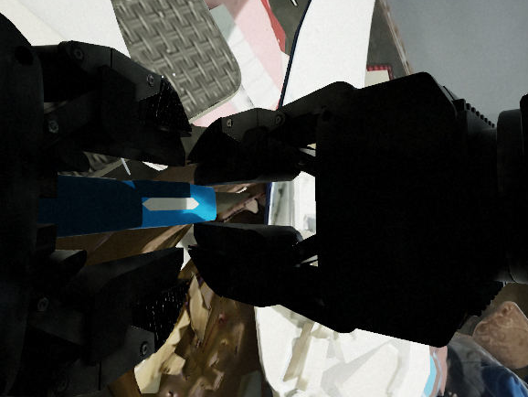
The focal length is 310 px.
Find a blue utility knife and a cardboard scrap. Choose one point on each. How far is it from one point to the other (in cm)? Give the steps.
Blue utility knife: pixel (177, 204), depth ≈ 19.2 cm
Cardboard scrap: pixel (195, 317), depth ≈ 37.9 cm
Offset in the image plane ≈ 15.8 cm
Depth offset = 37.9 - 19.2 = 18.7 cm
Straight-line distance = √(offset in the image plane² + depth offset²) = √(15.8² + 18.7²) = 24.5 cm
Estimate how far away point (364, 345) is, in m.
0.42
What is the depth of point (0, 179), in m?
0.06
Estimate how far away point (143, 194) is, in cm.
17.6
